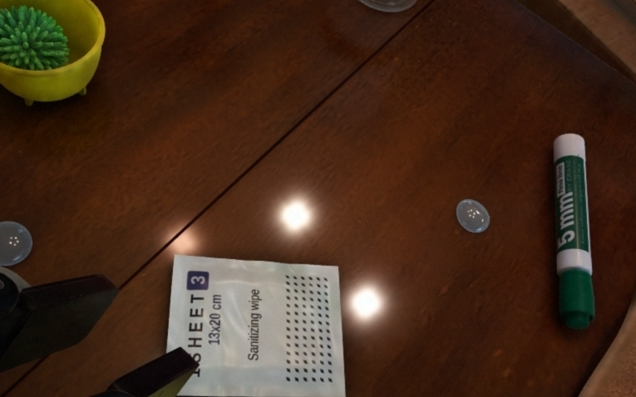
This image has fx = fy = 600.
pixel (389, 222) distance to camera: 32.3 cm
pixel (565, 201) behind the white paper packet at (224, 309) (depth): 7.0 cm
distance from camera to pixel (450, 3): 42.5 cm
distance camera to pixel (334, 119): 34.8 cm
